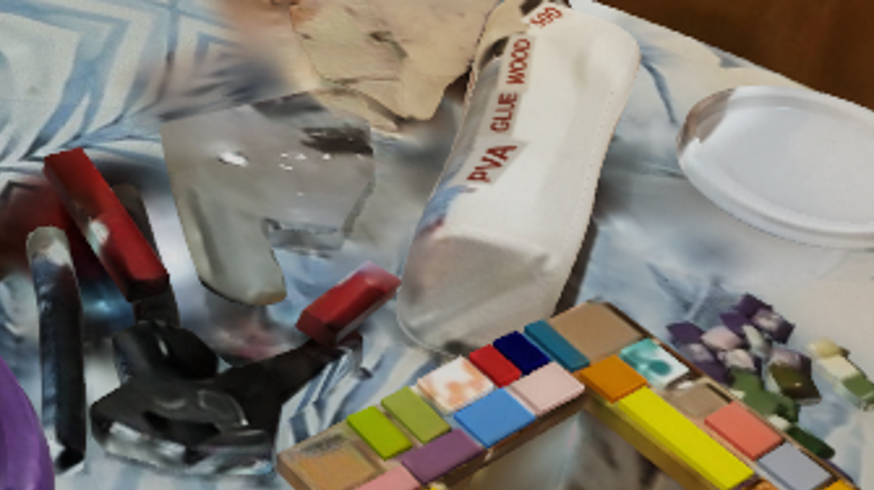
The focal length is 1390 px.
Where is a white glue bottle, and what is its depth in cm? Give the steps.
Position in the image: (554, 84)
Endpoints: (449, 158), (592, 207)
Size in pixels = √((592 - 449)² + (207 - 158)²) = 151 px
Physical size ≈ 5.8 cm
Depth = focal length × physical size / size in pixels = 1390 × 5.8 / 151 = 53.4 cm
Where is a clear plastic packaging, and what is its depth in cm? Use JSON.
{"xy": [311, 149], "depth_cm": 62.5}
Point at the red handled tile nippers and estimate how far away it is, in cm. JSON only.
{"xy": [210, 428], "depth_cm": 48.9}
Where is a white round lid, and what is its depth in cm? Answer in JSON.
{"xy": [836, 188], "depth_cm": 63.9}
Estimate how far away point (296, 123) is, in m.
0.64
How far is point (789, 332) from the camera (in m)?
0.56
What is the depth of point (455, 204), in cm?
50.9
